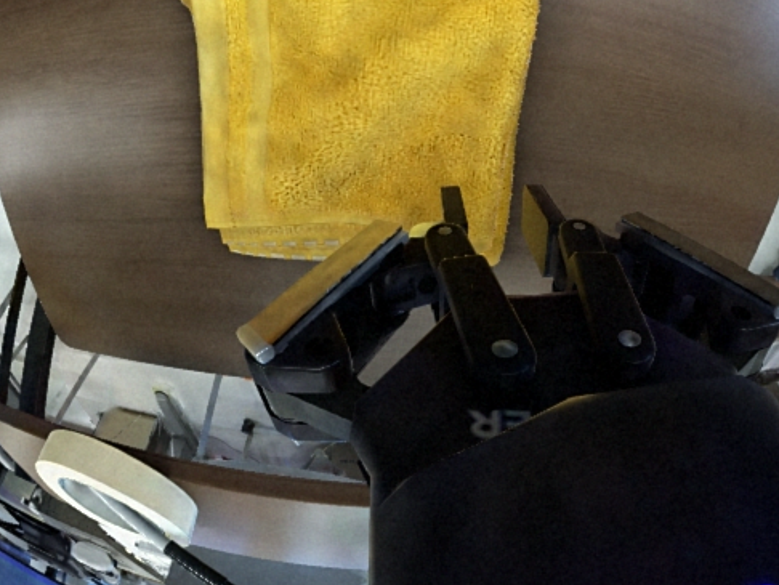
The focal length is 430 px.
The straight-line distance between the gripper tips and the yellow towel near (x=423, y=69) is 7.1 centimeters.
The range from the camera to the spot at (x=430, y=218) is 23.1 centimeters.
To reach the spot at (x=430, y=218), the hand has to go left.
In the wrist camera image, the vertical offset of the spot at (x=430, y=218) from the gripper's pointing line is 2.9 centimeters down.
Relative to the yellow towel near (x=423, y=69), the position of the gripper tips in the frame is lower.
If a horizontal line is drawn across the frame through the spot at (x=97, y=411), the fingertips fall above it.
